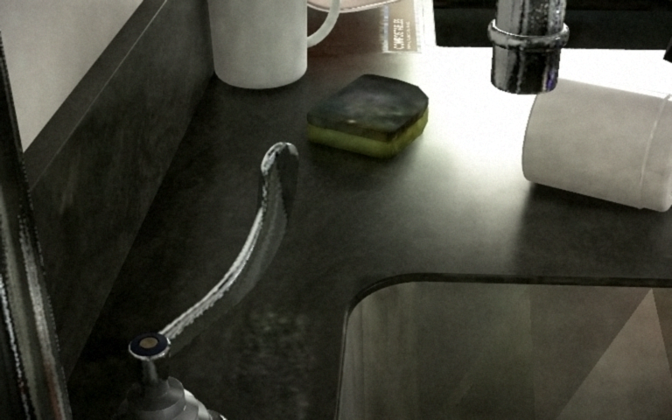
(1) what depth is the spot at (566,216) at
Answer in cm. A rough figure will do.
Solution: around 58 centimetres
(2) Quick one: depth of the white upright mug located at (256,27)? Answer in cm. A rough figure will do.
Solution: around 72 centimetres
(3) Estimate, in the real 3D scene, the distance from the spot at (184,250) to the sponge located at (382,115). Answer in cm. A rough figure will do.
Solution: around 19 centimetres
(4) camera to the sponge located at (382,115) distance pls
Answer in cm. A rough figure will do.
Solution: around 66 centimetres
(5) depth from camera for the spot at (617,297)
Answer in cm. A rough figure will do.
Solution: around 52 centimetres
(6) Give the depth of the spot at (184,250) relative to the camera. Answer in cm. A rough figure will do.
Solution: around 55 centimetres
